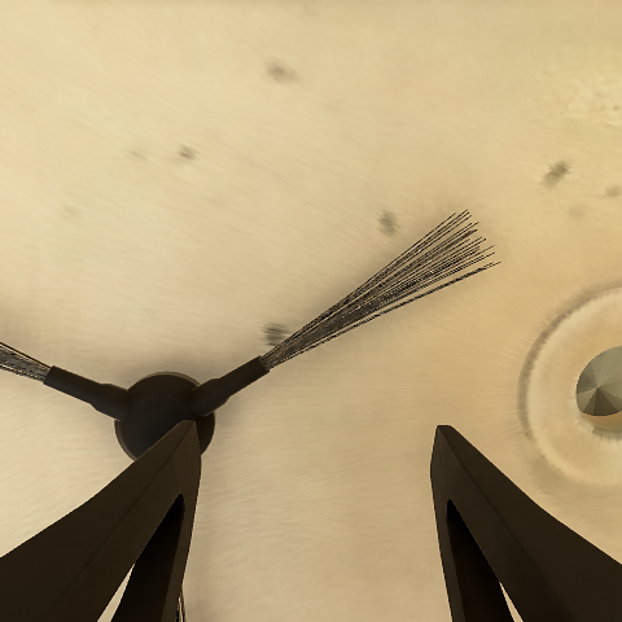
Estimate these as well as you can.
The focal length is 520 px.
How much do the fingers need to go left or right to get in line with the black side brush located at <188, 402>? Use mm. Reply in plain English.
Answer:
About 32 millimeters to the left.
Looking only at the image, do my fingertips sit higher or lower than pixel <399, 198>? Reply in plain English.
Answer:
The fingertips are lower in the image.
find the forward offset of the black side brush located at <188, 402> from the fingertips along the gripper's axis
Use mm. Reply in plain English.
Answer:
About 17 millimeters.
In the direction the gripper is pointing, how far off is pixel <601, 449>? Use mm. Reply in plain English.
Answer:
Roughly 34 millimeters ahead of the tips.
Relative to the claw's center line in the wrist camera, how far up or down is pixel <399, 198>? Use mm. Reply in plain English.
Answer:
It's 39 millimeters up.
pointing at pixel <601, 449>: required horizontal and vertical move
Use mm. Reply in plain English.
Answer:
Move the gripper 86 millimeters to the right and 33 millimeters down.
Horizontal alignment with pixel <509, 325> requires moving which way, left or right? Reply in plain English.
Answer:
Right, as far as I can tell.
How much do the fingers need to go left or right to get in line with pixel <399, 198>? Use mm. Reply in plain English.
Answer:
It's 21 millimeters to the right.
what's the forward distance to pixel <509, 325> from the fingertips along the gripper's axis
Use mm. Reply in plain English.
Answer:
Estimated 44 millimeters.
